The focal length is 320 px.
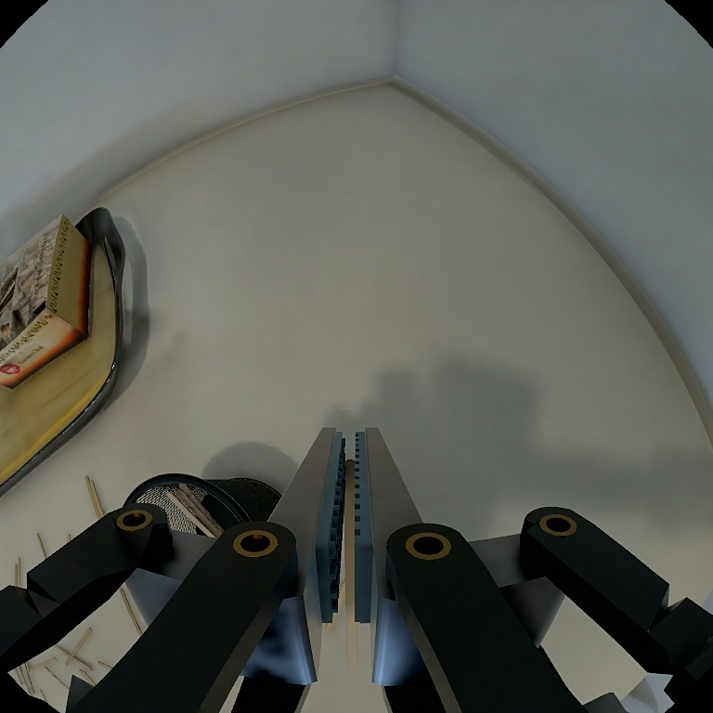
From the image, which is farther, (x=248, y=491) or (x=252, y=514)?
(x=248, y=491)

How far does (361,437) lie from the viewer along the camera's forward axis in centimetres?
9.8

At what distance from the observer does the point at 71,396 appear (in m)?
0.24

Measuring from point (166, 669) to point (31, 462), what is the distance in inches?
15.27

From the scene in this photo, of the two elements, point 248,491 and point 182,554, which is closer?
point 182,554

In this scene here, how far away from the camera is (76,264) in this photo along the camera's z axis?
10.45 inches

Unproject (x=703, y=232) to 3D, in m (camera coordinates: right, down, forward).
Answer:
(0.339, -0.121, 0.168)

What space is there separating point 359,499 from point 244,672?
0.04 m

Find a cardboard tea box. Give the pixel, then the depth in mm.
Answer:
[47, 342], 228 mm

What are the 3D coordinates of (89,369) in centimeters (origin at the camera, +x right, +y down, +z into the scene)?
(-27.5, 1.3, 25.6)

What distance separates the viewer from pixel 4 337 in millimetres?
213

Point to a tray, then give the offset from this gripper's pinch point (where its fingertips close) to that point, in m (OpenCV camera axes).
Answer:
[87,374], offset (-0.275, -0.017, 0.150)

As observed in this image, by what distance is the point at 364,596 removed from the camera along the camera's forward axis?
0.05 meters

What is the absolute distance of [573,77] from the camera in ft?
0.66

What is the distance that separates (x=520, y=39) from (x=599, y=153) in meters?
0.17

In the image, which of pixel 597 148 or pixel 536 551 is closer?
pixel 536 551

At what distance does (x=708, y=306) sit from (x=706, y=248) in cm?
6.4

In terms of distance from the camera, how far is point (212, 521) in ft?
0.54

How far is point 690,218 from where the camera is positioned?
0.577 feet
